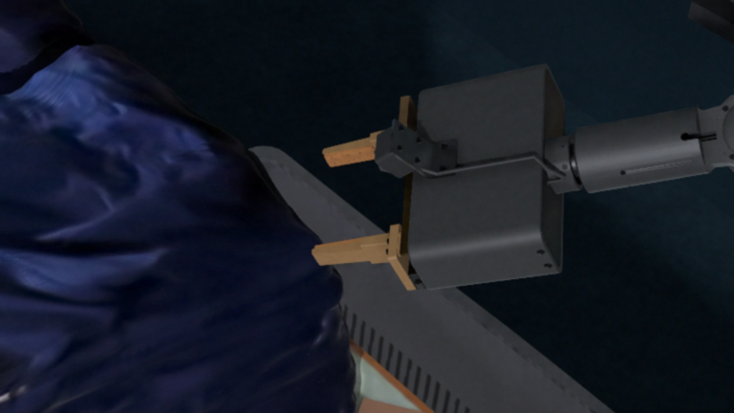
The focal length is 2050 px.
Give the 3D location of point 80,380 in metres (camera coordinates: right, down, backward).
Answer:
(-0.187, 0.114, -1.340)

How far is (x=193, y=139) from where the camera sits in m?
1.492

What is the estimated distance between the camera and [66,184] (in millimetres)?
1432

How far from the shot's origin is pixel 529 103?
131.5 centimetres

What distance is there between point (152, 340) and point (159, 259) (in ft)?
0.194

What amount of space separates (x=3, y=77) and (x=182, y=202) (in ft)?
0.680

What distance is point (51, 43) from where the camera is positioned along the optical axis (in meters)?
1.592

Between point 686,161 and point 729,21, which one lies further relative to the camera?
point 729,21

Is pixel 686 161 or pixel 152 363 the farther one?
pixel 152 363

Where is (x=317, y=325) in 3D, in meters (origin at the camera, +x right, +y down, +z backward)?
(-0.035, 0.084, -1.451)

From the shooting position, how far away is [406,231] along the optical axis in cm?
129.9

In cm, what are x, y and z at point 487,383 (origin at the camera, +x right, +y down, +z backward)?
(13.4, 19.7, -227.8)

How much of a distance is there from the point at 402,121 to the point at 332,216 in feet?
3.408

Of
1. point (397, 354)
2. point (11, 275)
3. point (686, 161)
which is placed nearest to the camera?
point (686, 161)

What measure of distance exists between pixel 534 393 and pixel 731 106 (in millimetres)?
994

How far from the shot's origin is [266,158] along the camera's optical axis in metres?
2.441

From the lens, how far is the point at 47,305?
1.347m

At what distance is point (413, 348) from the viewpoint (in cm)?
235.9

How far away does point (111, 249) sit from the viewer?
1394mm

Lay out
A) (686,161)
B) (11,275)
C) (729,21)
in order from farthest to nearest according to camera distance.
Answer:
(729,21) → (11,275) → (686,161)

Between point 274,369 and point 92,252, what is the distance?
0.529 ft

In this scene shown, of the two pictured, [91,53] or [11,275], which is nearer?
[11,275]

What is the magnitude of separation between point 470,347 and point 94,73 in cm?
85.9
